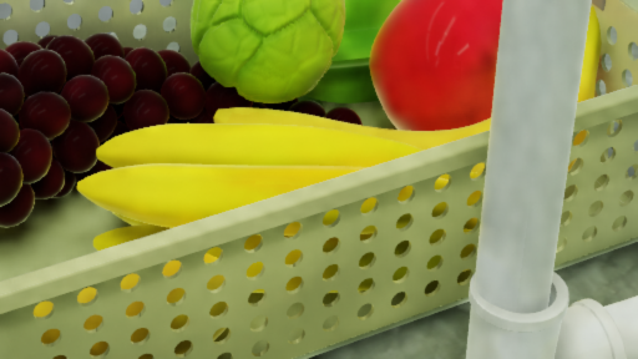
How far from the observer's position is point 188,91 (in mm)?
610

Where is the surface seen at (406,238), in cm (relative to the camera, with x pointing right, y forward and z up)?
(3.1, 50.8, -2.1)

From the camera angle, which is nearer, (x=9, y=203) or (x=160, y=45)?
(x=9, y=203)

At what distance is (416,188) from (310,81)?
0.413ft

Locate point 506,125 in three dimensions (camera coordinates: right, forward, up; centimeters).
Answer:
(5.6, 42.8, 1.6)

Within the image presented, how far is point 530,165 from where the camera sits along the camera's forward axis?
43.2 centimetres

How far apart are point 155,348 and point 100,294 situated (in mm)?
36

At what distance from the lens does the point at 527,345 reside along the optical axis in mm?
467

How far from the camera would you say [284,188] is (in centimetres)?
51.5

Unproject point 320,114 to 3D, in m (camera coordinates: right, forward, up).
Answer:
(0.001, 0.625, 0.028)

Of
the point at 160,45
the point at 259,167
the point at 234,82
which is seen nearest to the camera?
the point at 259,167

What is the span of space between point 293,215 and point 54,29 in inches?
8.02

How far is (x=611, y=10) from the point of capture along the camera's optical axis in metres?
0.575

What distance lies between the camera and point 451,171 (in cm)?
49.8

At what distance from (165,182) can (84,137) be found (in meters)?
0.075

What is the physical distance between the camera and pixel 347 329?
0.523 metres

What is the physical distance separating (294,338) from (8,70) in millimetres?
163

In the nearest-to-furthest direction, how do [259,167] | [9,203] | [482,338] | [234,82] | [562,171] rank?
[562,171]
[482,338]
[259,167]
[9,203]
[234,82]

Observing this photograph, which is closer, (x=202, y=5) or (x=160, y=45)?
(x=202, y=5)

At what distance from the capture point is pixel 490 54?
1.893ft

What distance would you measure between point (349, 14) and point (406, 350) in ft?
0.591

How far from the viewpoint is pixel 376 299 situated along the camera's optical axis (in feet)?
1.707

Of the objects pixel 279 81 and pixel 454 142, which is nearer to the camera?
pixel 454 142
